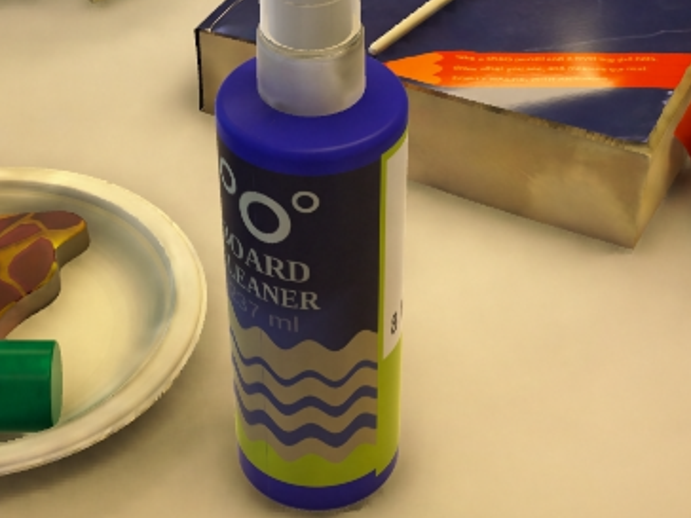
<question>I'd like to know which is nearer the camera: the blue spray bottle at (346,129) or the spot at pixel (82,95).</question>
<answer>The blue spray bottle at (346,129)</answer>
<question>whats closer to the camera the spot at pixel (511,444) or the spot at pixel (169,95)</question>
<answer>The spot at pixel (511,444)</answer>
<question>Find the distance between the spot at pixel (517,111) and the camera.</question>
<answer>572 mm</answer>
